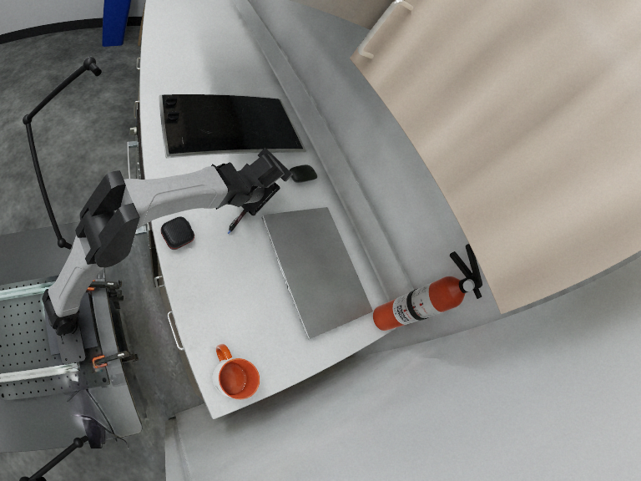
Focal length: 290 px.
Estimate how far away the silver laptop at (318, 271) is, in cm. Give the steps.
Real size: about 35.3 cm
Opposite edges: (294, 211), (340, 326)
Apparent size = sqrt((340 - 294)^2 + (326 - 211)^2) = 124 px
Depth = focal length * real size / apparent size = 290 * 35.3 / 124 = 82.6 cm
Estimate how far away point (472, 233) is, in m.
0.313
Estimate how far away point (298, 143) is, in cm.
100.1
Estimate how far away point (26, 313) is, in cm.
43.5
